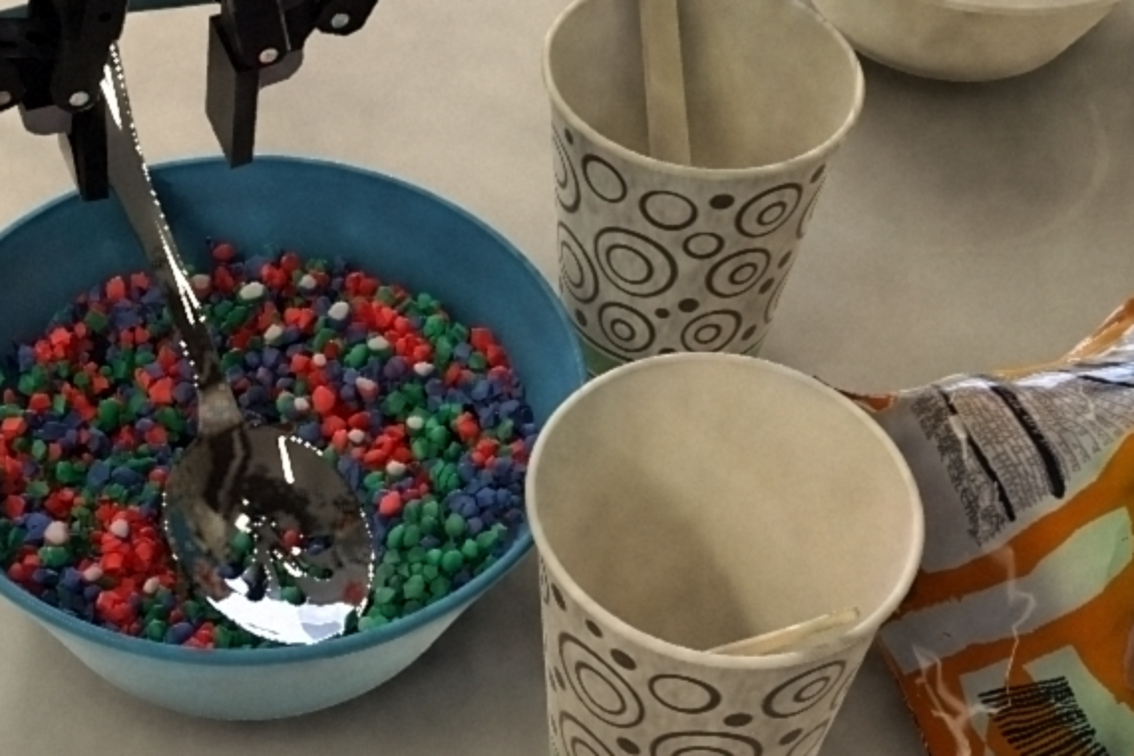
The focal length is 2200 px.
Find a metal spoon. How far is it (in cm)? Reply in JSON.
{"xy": [235, 470], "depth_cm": 58.5}
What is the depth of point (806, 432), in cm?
52.1
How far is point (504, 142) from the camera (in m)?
0.747
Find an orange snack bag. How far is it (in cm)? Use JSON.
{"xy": [1011, 585], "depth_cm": 56.3}
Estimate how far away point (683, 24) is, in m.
0.639
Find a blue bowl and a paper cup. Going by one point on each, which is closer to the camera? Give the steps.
Blue bowl: pixel (30, 269), depth ≈ 60.9 cm
Paper cup: pixel (627, 526), depth ≈ 54.4 cm
Depths: 54.4 < 60.9
Answer: paper cup
